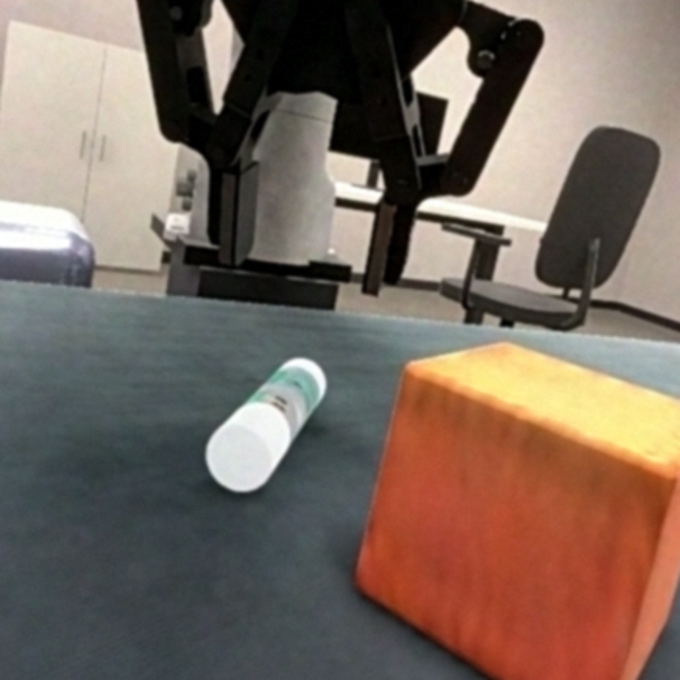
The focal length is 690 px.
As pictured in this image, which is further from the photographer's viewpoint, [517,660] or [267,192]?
[267,192]

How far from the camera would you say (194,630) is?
0.17 meters

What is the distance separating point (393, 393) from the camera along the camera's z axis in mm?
375

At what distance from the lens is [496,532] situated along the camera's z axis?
0.564 ft

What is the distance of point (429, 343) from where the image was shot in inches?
19.78

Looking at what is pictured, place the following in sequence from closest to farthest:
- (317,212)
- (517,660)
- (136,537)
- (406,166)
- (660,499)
1. (660,499)
2. (517,660)
3. (136,537)
4. (406,166)
5. (317,212)

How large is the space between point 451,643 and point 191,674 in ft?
0.21

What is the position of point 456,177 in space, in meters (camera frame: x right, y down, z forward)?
(0.038, -0.054, 0.223)

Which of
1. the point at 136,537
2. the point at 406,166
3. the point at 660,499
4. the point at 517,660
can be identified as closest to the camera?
the point at 660,499

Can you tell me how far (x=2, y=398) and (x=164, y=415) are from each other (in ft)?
0.21

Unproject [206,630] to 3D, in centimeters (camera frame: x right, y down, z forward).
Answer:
(-3.2, 6.9, 17.3)

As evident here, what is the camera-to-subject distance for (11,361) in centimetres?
30.9

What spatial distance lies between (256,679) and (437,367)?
0.279ft

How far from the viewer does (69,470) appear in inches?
9.04

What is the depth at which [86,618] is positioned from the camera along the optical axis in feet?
0.55

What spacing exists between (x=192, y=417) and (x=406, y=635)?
0.14 m

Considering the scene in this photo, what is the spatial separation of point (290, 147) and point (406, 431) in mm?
493

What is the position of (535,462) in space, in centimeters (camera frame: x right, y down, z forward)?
(4.5, 2.8, 16.5)

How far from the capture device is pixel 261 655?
0.553 feet

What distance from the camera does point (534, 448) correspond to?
165mm

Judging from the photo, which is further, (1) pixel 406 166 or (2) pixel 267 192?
(2) pixel 267 192

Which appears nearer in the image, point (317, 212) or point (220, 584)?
point (220, 584)

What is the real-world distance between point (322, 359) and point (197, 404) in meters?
0.12
